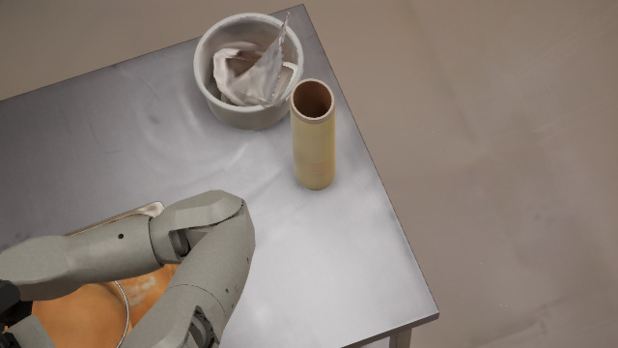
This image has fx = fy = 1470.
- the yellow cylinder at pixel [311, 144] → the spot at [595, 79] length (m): 1.52
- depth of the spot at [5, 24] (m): 4.28
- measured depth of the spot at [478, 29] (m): 4.24
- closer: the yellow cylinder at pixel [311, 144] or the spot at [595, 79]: yellow cylinder at pixel [311, 144]
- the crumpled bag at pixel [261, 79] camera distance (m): 3.05
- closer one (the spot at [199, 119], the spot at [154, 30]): spot at [199, 119]
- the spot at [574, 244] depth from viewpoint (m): 3.93
